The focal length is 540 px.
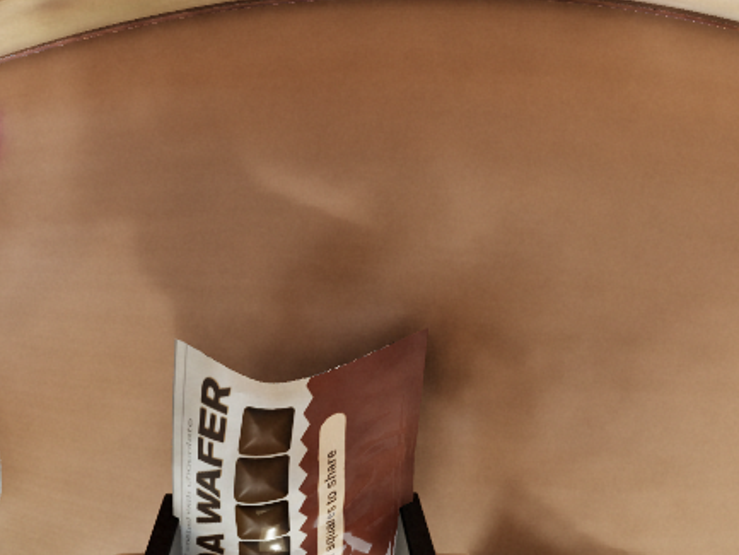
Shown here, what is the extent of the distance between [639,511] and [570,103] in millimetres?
131

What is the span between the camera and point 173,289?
16.6cm

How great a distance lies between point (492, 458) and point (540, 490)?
0.02m

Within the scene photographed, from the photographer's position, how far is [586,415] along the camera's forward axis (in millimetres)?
154

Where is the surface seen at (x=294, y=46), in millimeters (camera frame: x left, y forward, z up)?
(20, 147, 67)

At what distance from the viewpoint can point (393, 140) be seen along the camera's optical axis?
0.15 metres

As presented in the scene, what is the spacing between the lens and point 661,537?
158mm

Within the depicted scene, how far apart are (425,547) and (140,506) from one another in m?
0.12

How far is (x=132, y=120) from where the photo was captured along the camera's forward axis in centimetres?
15.7

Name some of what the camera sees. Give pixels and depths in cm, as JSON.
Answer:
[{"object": "snack packet", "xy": [284, 499], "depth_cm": 12.2}]

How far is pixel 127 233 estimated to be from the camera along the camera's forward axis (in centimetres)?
16.5

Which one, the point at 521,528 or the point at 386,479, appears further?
the point at 521,528

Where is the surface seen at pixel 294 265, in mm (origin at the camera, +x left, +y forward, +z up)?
(22, 159, 4)

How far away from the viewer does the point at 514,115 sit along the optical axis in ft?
0.47

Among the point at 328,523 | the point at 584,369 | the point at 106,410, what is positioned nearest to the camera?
the point at 328,523

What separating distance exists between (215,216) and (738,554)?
224 millimetres

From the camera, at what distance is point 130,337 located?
0.564ft

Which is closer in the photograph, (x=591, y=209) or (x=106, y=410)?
(x=591, y=209)
